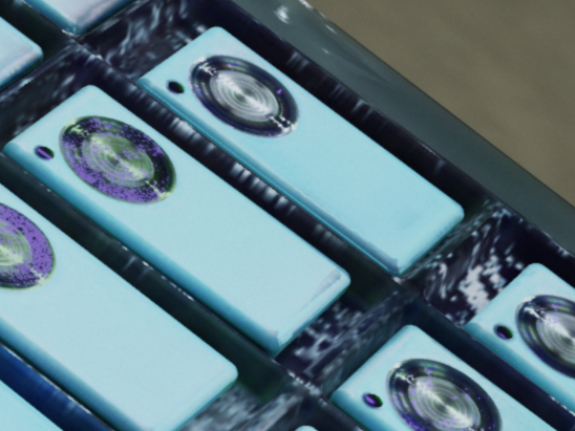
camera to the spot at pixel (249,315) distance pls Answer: roughly 3.7 feet
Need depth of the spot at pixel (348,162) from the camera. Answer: roughly 4.0 feet
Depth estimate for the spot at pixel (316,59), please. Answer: roughly 4.2 feet
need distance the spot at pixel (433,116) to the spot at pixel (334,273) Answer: roughly 0.4 feet
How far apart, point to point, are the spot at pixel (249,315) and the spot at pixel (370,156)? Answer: roughly 0.4 feet
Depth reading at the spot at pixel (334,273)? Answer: roughly 3.8 feet
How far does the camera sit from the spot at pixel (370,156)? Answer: roughly 4.0 feet
